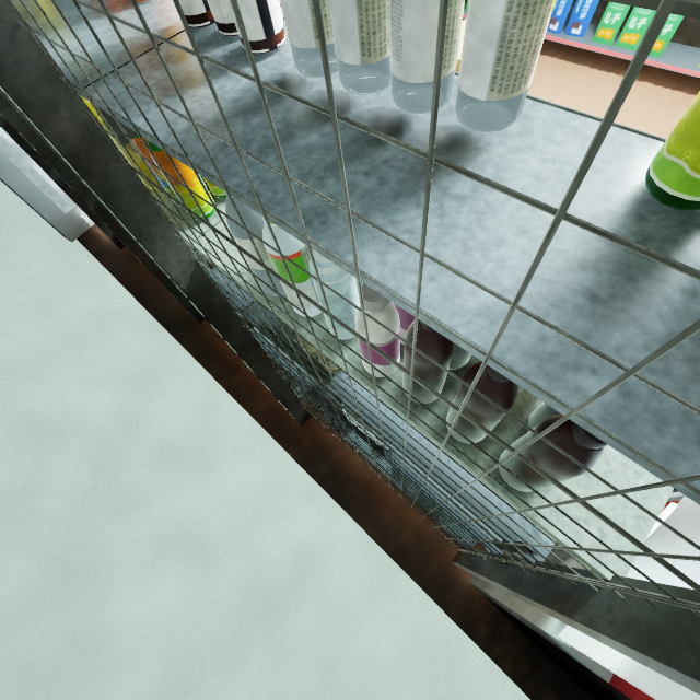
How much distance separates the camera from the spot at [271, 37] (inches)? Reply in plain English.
The camera is separated from the spot at [271, 37] by 18.7 inches.

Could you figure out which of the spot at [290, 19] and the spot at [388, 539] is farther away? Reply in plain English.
Ranking the spot at [290, 19] and the spot at [388, 539] by depth, the farther comes out as the spot at [388, 539].

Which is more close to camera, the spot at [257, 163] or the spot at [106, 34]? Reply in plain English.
Between the spot at [257, 163] and the spot at [106, 34], the one that comes first in depth is the spot at [257, 163].

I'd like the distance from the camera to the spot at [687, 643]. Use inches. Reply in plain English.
The camera sees the spot at [687, 643] at a depth of 11.3 inches.

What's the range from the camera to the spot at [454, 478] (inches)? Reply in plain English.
Along the camera's viewing axis, the spot at [454, 478] is 29.9 inches out.

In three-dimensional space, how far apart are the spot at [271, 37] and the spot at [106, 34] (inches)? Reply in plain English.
A straight line from the spot at [271, 37] to the spot at [106, 34] would be 12.8 inches long.

